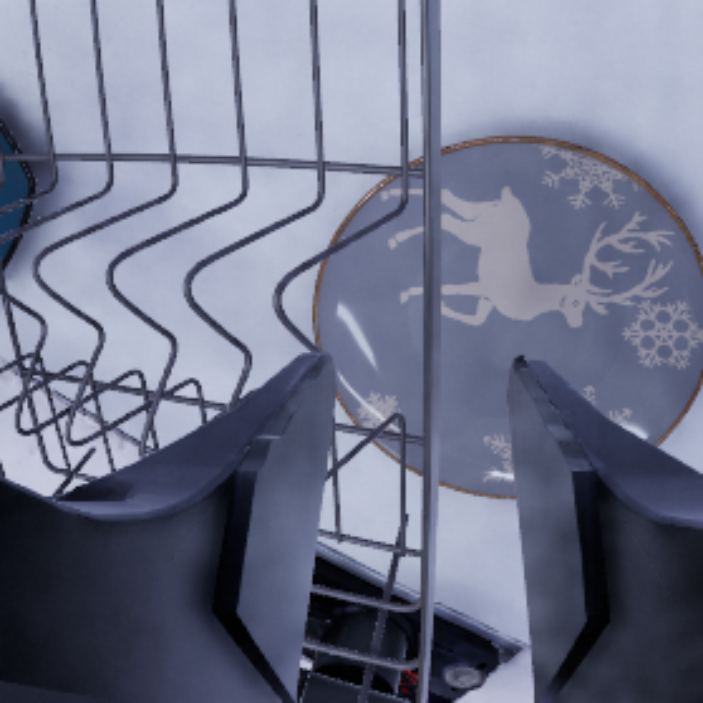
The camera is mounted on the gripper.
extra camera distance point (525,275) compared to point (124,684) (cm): 35.1
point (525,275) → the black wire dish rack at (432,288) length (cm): 24.5
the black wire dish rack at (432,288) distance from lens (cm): 17.9
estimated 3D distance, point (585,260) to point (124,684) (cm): 37.3
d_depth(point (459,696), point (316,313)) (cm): 16.1
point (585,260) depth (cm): 39.8
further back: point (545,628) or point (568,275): point (568,275)
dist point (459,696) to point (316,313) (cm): 35.1
